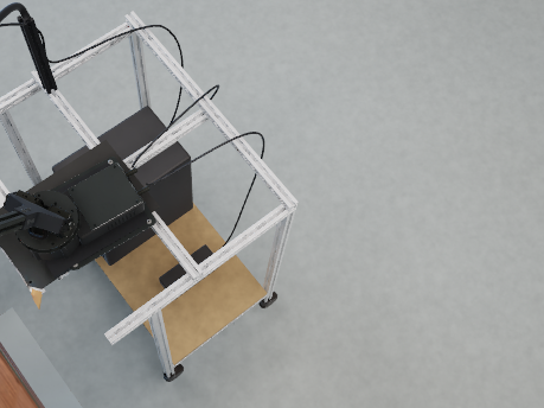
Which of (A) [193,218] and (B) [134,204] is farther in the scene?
(A) [193,218]

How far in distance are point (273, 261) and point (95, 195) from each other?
527mm

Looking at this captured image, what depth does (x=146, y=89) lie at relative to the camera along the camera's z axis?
1.77 m

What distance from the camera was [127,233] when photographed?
133.3 cm

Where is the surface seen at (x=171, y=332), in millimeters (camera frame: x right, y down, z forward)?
(-236, 299, 1857)

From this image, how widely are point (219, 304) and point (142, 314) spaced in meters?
0.56

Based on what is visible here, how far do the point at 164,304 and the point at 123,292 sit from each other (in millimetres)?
569

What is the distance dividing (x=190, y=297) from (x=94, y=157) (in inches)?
23.14

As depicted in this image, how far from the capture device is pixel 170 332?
1857mm

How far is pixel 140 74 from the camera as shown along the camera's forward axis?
5.575 feet

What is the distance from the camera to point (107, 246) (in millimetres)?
1322

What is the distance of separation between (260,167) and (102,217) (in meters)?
0.30

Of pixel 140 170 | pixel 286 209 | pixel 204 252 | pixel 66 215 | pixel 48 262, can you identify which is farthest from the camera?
pixel 204 252

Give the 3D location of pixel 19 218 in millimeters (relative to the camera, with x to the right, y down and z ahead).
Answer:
(-359, 21, 1129)

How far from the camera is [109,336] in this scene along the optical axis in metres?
1.32

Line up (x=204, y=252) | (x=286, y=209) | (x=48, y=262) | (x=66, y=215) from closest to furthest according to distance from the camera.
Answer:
1. (x=66, y=215)
2. (x=48, y=262)
3. (x=286, y=209)
4. (x=204, y=252)

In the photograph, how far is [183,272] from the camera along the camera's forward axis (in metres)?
1.88

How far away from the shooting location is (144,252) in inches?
75.79

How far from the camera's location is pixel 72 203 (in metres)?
1.27

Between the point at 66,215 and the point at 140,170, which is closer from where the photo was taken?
the point at 66,215

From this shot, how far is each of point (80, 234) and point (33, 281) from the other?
0.377 feet

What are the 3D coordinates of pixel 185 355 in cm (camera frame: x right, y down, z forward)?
(-20.0, 34.8, 184.1)

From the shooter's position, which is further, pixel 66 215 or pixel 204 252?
pixel 204 252
